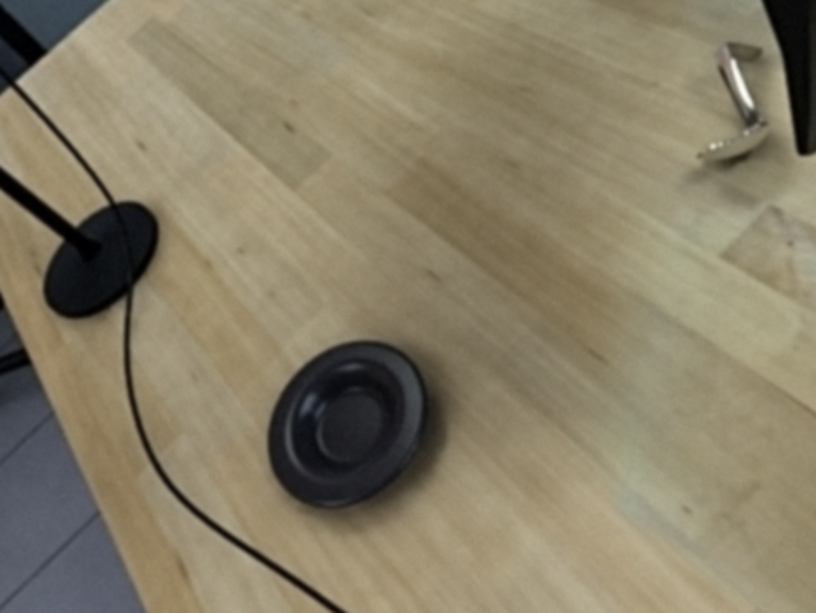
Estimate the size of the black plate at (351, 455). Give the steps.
Real size ≈ 10.8 cm
Edge pixels: (282, 488), (410, 360)
Size in pixels = √((410 − 282)² + (488 − 360)²) = 181 px
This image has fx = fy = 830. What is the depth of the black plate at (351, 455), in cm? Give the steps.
Depth = focal length × real size / size in pixels = 830 × 10.8 / 181 = 49.5 cm
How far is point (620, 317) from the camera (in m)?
0.489
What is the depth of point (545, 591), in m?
0.421
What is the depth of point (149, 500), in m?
0.566
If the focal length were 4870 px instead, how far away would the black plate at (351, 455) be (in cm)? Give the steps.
Depth = focal length × real size / size in pixels = 4870 × 10.8 / 181 = 290.6 cm
